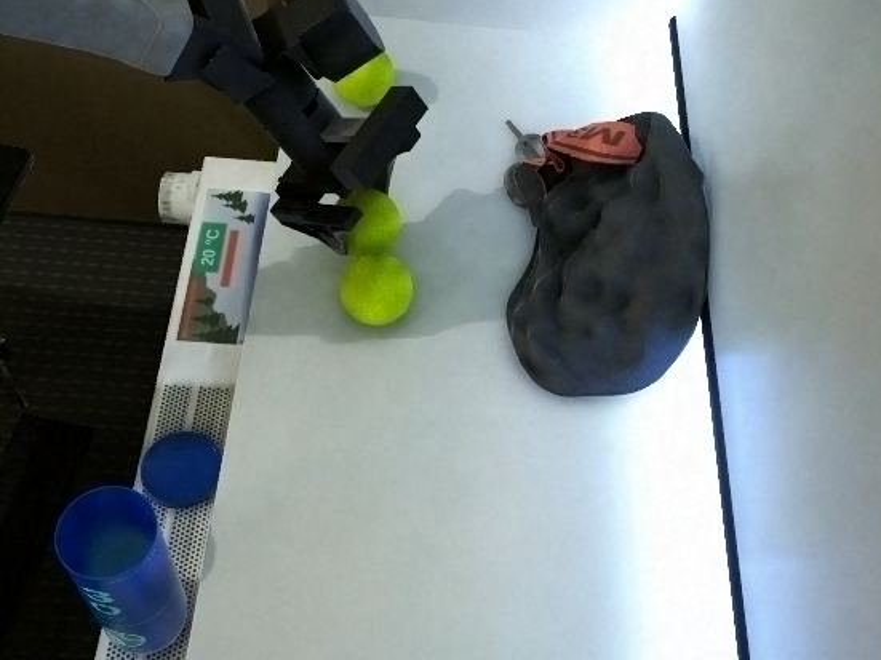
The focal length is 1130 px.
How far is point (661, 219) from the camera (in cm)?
104.9
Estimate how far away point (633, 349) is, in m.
1.014
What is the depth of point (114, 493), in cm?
89.1
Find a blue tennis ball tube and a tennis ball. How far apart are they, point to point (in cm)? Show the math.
Blue tennis ball tube: pixel (104, 568), depth ≈ 98.4 cm
Tennis ball: pixel (386, 278), depth ≈ 99.5 cm
Difference across the image ≈ 35.0 cm
Depth difference = 99.5 - 98.4 = 1.1 cm
Distance = √(difference across the image² + depth difference²) = √(35.0² + 1.1²) = 35.0 cm
